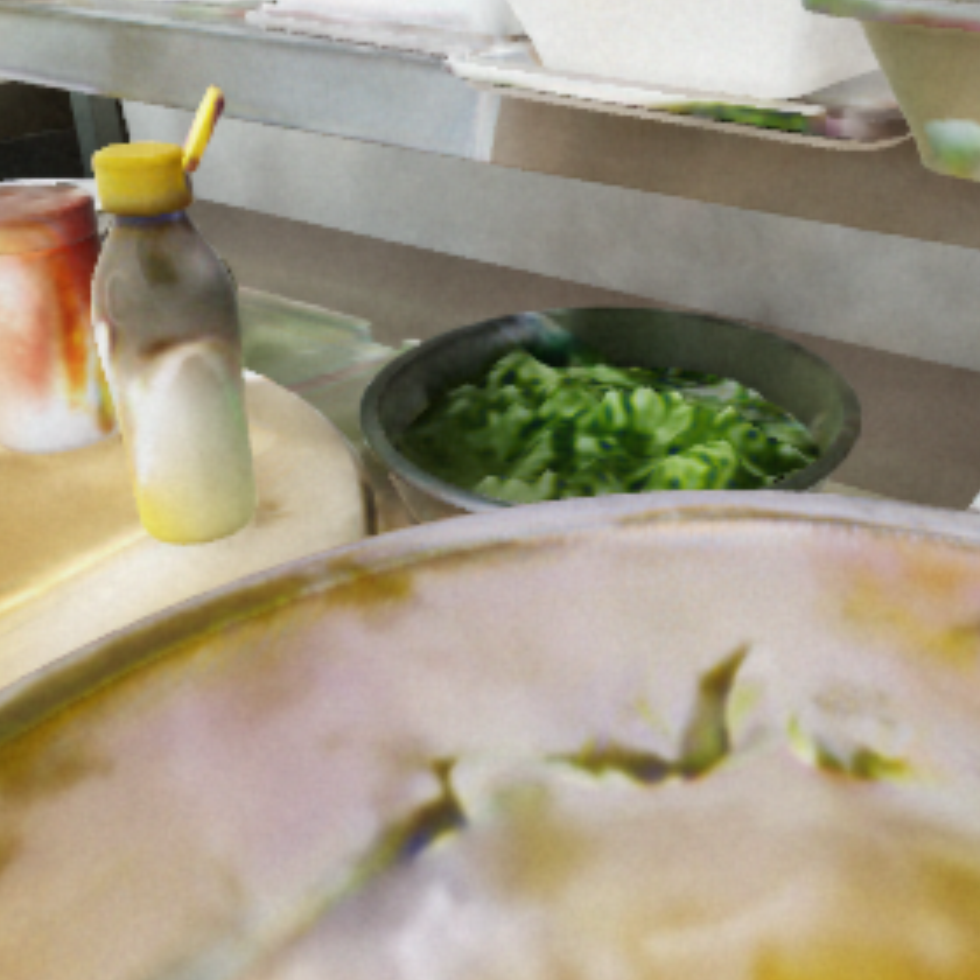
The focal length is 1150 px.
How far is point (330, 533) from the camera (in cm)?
47.4
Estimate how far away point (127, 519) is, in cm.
48.1
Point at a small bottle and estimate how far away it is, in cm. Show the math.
Position in the image: (173, 407)
Edges: (151, 140), (186, 545)
Size in pixels = sqrt((186 - 151)**2 + (545 - 140)**2) = 407 px
True size ~ 15.7 cm
Depth = focal length * true size / size in pixels = 1150 * 15.7 / 407 = 44.4 cm
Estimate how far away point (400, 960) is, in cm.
30.4
